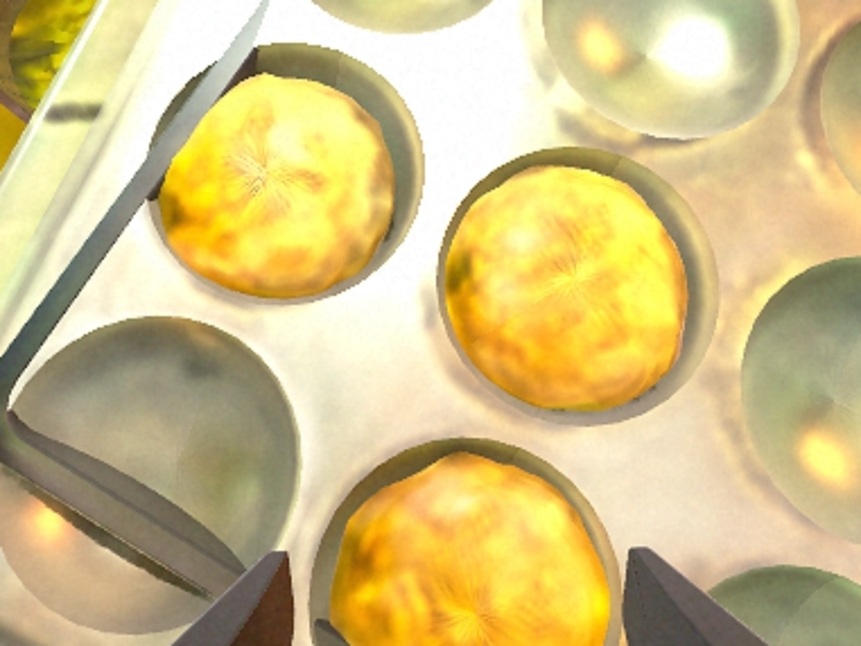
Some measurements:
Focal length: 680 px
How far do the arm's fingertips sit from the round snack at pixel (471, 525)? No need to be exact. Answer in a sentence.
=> From the fingertips, the distance to the round snack at pixel (471, 525) comes to 4 cm.
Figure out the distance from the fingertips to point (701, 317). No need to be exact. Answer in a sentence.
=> From the fingertips, the distance to point (701, 317) comes to 9 cm.
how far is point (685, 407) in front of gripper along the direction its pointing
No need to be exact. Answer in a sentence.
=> Ignoring sideways offset, point (685, 407) is ahead of the fingertips along the gripper's pointing direction by 5 cm.
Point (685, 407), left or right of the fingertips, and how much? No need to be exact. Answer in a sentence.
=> The lateral shift required before the jaws line up with point (685, 407) is 5 cm to the right.
